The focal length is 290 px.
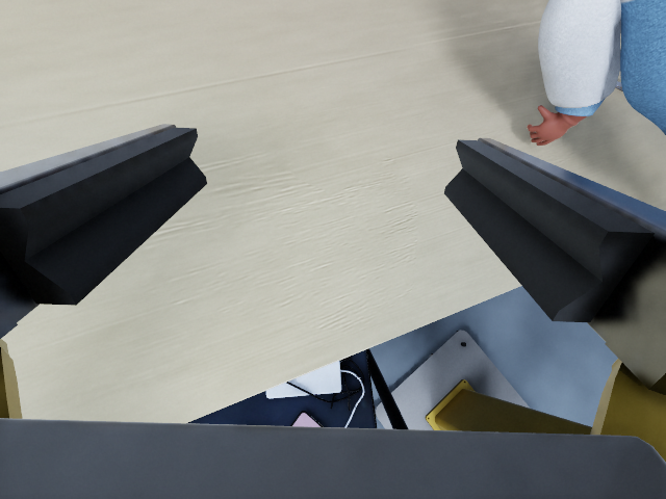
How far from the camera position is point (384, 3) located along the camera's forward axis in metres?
0.504

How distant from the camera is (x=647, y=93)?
0.297 meters

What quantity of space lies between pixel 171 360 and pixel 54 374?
0.364ft

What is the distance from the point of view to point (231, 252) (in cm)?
35.0

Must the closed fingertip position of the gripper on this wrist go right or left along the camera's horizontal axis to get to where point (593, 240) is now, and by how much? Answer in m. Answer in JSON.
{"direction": "right", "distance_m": 0.045}

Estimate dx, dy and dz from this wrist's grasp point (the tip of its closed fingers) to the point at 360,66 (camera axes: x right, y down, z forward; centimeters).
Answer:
(4.5, -24.7, 33.4)

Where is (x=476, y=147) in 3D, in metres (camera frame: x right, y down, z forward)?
(0.046, -0.033, 0.094)

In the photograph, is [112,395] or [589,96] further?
[589,96]

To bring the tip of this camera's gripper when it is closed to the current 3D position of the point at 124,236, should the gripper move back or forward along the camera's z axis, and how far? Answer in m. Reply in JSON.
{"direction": "back", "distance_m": 0.054}

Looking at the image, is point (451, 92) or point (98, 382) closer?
point (98, 382)

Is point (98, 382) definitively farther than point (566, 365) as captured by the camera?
No

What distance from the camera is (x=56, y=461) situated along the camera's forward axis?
0.054 ft

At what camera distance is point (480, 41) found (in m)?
0.503

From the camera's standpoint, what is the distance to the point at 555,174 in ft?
0.224

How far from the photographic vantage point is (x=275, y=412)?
580mm

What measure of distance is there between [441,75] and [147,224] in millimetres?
530

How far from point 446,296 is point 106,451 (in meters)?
0.382

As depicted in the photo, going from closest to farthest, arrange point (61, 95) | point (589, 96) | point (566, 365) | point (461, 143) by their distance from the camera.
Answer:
point (461, 143) < point (589, 96) < point (61, 95) < point (566, 365)

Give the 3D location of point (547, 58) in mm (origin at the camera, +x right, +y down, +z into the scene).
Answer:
(243, -216, 329)

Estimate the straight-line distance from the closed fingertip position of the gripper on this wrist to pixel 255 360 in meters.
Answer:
0.268

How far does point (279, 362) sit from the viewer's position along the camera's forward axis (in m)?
0.320

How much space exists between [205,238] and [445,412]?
957 mm

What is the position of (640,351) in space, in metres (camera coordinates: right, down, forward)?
(0.050, 0.017, 0.048)

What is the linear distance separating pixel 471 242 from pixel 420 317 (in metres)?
0.126

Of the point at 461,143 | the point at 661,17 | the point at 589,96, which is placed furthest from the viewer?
the point at 589,96

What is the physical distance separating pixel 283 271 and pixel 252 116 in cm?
22.8

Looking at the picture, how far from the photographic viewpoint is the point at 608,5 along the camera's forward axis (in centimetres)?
27.4
